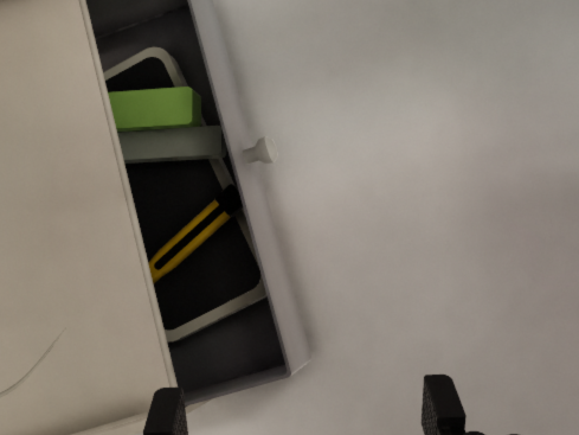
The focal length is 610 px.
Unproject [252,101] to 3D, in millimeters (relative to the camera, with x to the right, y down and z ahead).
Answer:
(-22, -70, 370)

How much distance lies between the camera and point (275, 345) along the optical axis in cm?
34.7

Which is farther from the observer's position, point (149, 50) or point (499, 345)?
point (149, 50)

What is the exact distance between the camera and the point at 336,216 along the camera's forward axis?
1.156 feet

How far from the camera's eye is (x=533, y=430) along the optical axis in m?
0.320

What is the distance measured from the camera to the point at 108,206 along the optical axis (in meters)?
0.305

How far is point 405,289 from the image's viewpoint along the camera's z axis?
0.340 m

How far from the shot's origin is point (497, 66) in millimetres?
343

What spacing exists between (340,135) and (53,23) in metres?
0.164

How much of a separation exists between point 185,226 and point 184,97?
0.235 feet

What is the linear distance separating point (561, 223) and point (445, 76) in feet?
0.342

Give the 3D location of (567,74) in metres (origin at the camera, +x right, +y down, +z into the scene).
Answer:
(0.155, -0.080, 0.335)

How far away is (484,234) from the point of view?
335mm

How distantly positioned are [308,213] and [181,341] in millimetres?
103

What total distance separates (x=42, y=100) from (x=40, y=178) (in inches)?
1.59

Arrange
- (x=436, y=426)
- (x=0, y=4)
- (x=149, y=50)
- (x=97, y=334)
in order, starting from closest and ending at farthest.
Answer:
(x=436, y=426) → (x=97, y=334) → (x=0, y=4) → (x=149, y=50)

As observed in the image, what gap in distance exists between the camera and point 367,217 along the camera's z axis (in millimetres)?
349

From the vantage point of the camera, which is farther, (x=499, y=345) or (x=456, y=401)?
(x=499, y=345)

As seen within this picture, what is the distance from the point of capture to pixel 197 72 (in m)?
0.374

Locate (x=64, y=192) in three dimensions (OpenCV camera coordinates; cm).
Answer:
(-11.0, -1.2, 30.7)

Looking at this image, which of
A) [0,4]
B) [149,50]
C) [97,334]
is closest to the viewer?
[97,334]

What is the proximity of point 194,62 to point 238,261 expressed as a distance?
4.98 inches

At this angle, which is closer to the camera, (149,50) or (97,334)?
(97,334)
